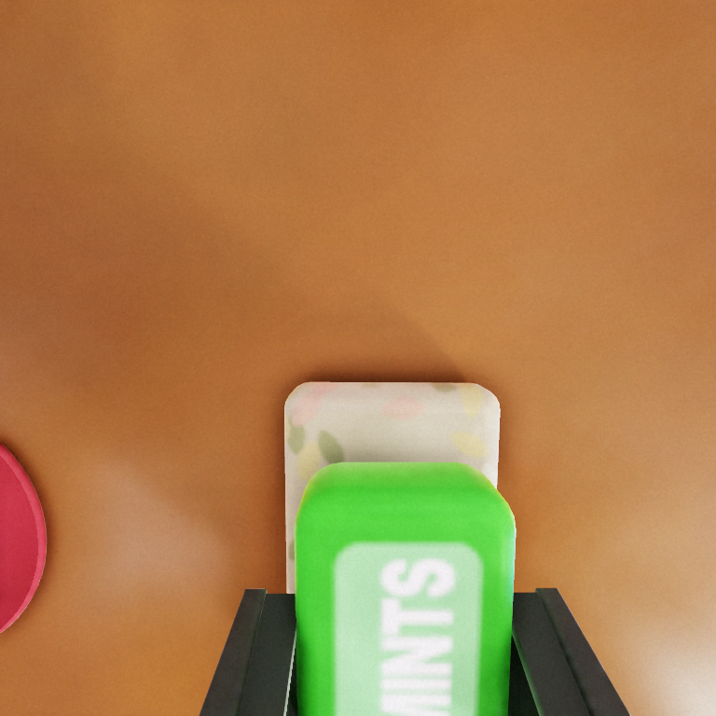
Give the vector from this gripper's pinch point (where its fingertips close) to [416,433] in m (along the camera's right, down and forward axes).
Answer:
(0.006, -0.040, 0.016)

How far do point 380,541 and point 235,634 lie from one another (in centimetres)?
3.5

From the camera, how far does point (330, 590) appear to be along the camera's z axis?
0.079m

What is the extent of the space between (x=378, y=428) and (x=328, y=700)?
0.192 feet

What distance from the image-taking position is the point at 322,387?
0.116 meters

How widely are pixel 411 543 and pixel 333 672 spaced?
0.101 ft

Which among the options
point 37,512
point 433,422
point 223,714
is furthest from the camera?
point 37,512

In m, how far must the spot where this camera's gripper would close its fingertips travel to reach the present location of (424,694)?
0.016

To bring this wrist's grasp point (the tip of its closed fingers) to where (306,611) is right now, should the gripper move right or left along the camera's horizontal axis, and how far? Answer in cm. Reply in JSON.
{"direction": "left", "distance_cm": 2.0}

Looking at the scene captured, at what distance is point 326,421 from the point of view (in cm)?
11.1

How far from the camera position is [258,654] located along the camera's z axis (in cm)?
7.8

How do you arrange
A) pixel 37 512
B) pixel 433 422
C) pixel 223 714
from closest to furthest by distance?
1. pixel 223 714
2. pixel 433 422
3. pixel 37 512

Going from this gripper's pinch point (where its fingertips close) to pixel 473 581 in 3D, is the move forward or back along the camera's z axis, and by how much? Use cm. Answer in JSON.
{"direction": "back", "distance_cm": 1.7}

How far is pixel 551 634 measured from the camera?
0.082 m

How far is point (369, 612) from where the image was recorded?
80 millimetres

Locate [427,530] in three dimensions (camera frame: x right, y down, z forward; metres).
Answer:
(0.013, 0.033, 0.078)

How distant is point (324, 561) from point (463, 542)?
2.7cm

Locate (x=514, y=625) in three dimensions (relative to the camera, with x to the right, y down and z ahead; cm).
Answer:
(3.2, 5.4, 8.4)

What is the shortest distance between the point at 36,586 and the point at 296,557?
0.113 meters

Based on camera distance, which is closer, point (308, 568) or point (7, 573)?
point (308, 568)

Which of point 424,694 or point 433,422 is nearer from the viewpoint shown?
point 424,694

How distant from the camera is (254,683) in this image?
0.074m

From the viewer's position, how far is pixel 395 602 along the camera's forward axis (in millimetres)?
80

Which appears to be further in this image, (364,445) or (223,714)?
(364,445)

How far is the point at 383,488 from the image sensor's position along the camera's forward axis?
8.2 cm

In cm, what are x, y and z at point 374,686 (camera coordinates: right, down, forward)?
(0.3, 6.5, 8.2)

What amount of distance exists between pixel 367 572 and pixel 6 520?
4.99 inches
